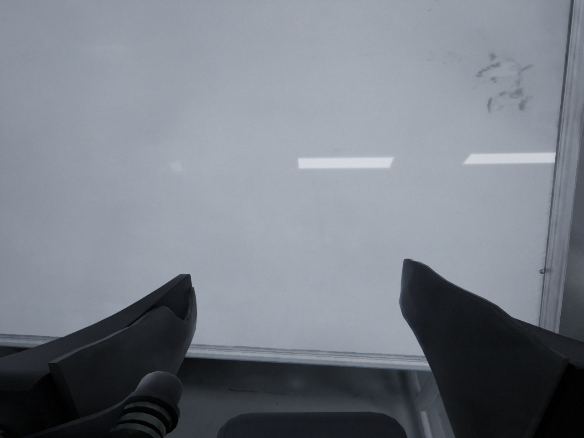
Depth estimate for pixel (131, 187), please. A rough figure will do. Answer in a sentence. Its depth is about 13 inches.
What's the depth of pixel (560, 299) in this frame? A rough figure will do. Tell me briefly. Looks like 11 inches.
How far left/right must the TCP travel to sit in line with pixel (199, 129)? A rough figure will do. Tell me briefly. 4 inches left to line up with pixel (199, 129).
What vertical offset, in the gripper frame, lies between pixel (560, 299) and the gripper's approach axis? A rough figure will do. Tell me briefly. Roughly 4 inches down.
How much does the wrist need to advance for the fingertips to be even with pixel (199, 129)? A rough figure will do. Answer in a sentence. I'd say 9 inches.
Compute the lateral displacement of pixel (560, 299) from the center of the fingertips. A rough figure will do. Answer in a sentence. My estimate is 11 inches right.
